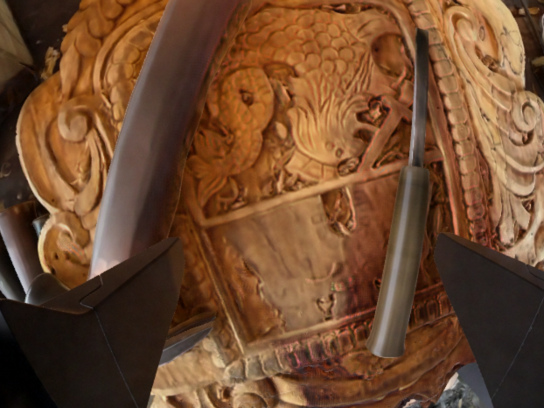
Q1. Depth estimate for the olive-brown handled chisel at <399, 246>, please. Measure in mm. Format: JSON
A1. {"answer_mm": 187}

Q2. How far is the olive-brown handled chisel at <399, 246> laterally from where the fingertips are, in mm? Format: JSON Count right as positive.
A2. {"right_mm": 59}

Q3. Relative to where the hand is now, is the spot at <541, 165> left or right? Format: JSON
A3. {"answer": "right"}

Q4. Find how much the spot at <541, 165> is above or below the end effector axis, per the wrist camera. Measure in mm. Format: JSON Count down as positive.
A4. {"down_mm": -15}

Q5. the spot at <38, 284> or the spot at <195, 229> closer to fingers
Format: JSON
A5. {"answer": "spot at <195, 229>"}

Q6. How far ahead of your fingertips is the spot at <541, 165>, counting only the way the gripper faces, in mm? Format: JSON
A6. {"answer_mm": 105}

